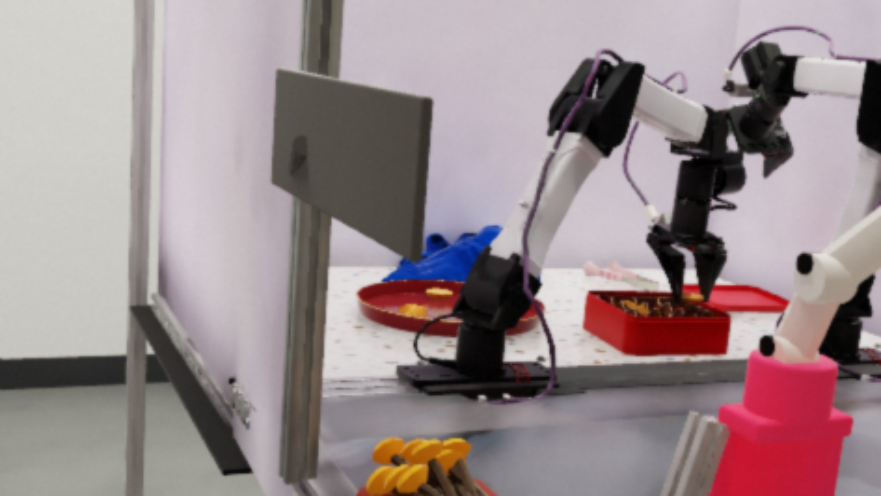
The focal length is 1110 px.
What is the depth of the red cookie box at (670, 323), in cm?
180.8
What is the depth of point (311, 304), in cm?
102.0
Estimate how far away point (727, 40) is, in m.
2.443
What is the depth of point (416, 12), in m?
2.090
